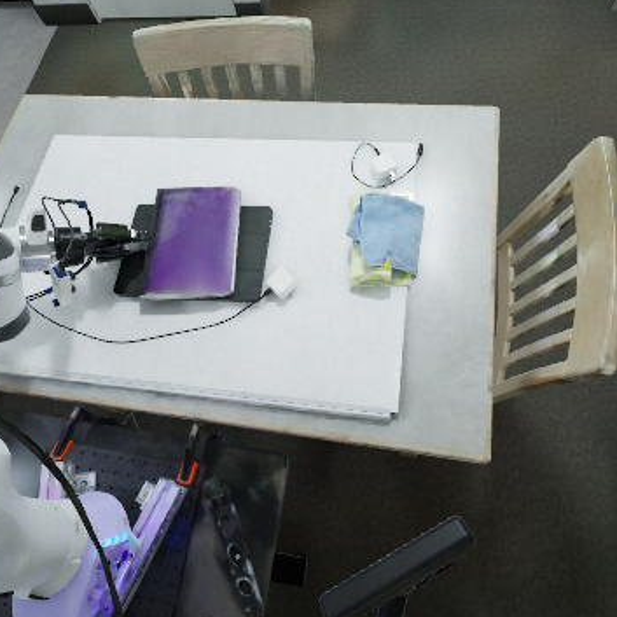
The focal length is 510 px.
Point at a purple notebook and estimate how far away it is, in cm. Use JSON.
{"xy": [198, 257], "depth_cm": 102.9}
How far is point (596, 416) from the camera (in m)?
1.542
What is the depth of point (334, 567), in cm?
147.3
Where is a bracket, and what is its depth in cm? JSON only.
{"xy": [236, 570], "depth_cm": 83.6}
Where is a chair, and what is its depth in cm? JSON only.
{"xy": [605, 315], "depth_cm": 78.1}
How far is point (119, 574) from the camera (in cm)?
79.9
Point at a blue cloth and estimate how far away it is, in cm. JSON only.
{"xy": [399, 242], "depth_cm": 98.2}
